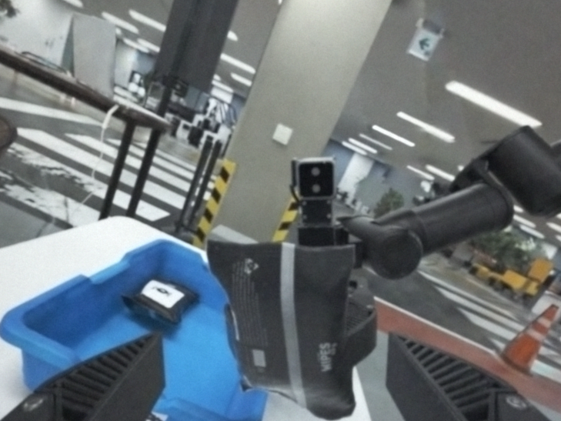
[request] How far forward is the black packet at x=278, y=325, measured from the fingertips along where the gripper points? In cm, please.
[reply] 2.5 centimetres
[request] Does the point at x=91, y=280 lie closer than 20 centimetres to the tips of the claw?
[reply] no
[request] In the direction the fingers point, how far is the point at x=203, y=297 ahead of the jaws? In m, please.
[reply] 0.380 metres
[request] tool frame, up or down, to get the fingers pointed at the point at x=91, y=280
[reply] down
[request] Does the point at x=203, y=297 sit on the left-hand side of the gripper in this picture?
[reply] yes
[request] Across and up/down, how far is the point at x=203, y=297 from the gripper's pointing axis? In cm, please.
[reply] 12.9 centimetres to the left and 11.8 centimetres down
